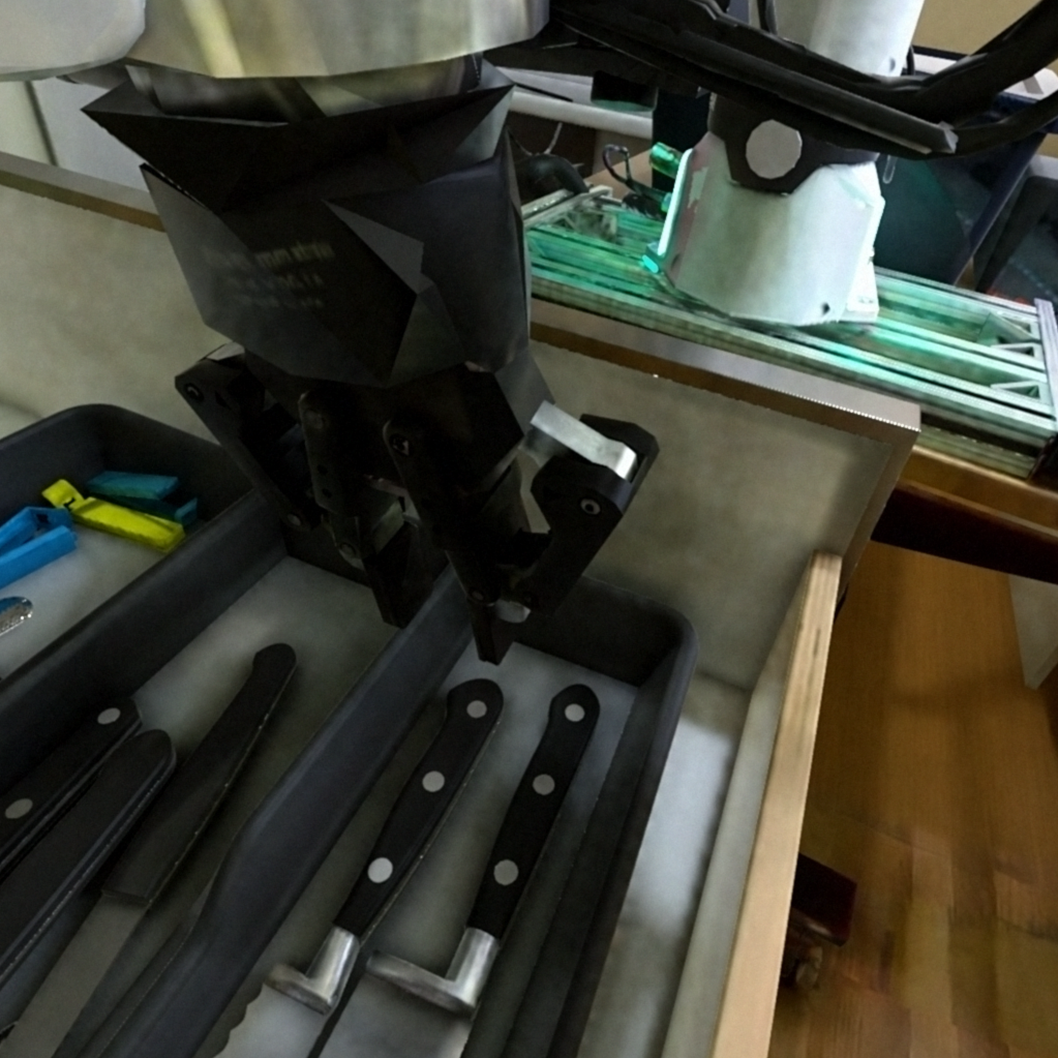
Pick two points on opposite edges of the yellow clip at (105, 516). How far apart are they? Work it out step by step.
Physical size ≈ 6.8 cm
Edge pixels: (42, 492), (176, 543)
Size in pixels = √((176 - 42)² + (543 - 492)²) = 143 px
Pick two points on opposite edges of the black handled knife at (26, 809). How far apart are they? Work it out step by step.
Physical size ≈ 1.8 cm
Edge pixels: (8, 792), (47, 828)
Size in pixels = √((47 - 8)² + (828 - 792)²) = 53 px
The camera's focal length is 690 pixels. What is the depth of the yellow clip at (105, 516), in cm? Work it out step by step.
Distance = focal length × physical size / size in pixels = 690 × 6.8 / 143 = 32.8 cm
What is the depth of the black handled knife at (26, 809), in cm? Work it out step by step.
Distance = focal length × physical size / size in pixels = 690 × 1.8 / 53 = 23.4 cm
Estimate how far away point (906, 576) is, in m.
1.481
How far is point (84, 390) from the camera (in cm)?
40.1
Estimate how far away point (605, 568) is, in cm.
32.2
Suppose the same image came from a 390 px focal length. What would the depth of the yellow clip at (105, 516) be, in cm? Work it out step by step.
Distance = focal length × physical size / size in pixels = 390 × 6.8 / 143 = 18.5 cm
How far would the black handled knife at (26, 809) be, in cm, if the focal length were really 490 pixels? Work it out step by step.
Distance = focal length × physical size / size in pixels = 490 × 1.8 / 53 = 16.6 cm
